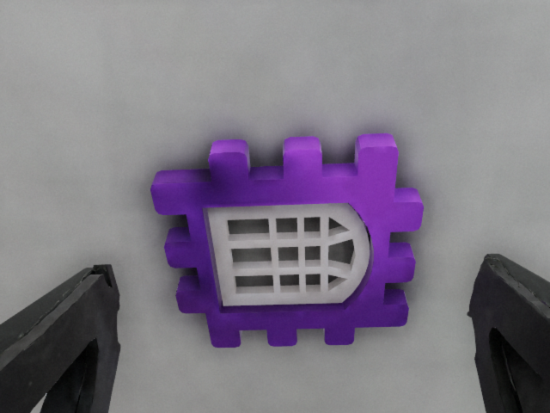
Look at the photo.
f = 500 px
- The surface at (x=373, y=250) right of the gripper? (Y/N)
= Y
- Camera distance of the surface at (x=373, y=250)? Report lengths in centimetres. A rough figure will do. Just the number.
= 10
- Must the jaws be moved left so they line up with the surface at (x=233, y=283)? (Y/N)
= Y
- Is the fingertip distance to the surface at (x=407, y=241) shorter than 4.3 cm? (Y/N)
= Y
